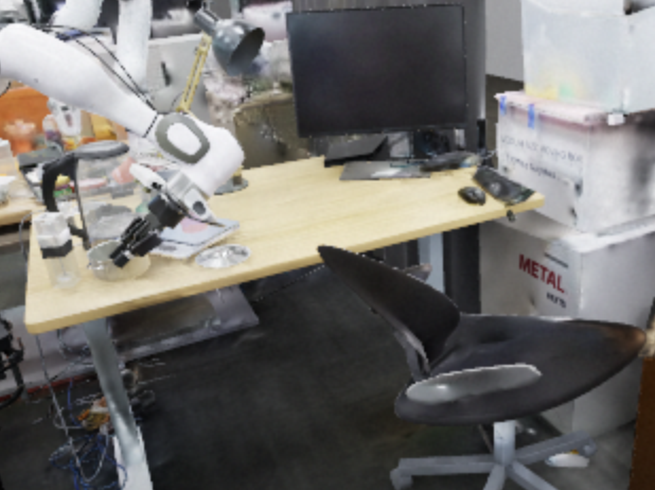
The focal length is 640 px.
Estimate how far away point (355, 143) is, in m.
2.220
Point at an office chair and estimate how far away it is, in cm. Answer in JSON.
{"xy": [499, 353], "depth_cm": 158.9}
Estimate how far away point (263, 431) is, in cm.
209.6
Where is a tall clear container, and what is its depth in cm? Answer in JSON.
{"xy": [58, 257], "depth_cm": 131.5}
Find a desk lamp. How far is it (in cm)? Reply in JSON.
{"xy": [232, 45], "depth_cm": 159.7}
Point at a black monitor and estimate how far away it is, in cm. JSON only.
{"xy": [346, 56], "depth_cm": 184.9}
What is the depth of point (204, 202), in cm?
134.2
